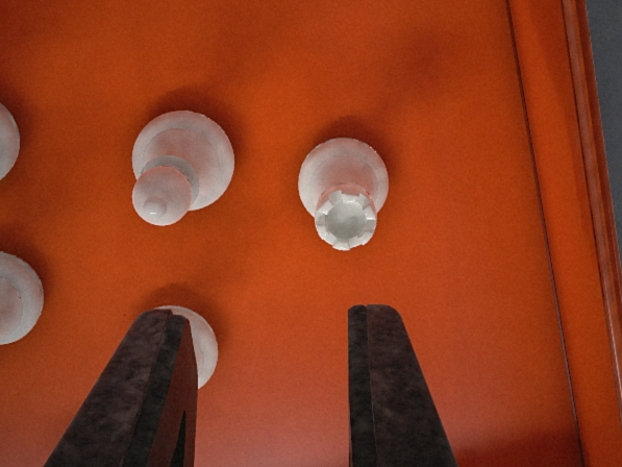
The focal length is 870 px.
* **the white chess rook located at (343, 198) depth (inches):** 6
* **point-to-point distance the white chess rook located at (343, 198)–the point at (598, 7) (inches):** 3
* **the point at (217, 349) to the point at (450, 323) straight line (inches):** 2
